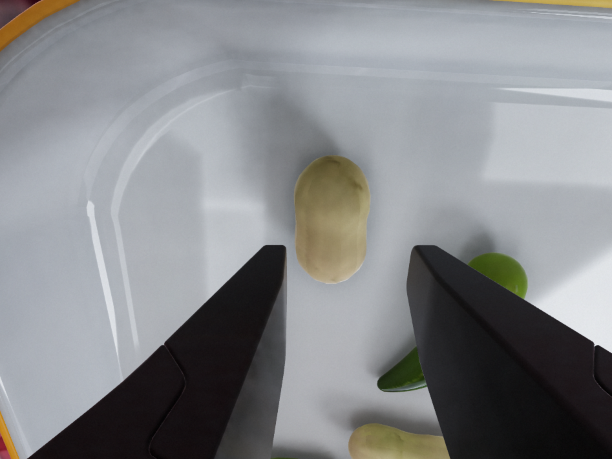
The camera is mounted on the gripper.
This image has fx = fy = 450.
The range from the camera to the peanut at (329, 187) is 9 cm.
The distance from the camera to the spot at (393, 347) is 13 cm.
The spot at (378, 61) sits 9 cm from the camera.
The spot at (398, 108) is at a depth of 10 cm.
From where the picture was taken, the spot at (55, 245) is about 10 cm away.
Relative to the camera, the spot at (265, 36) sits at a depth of 8 cm.
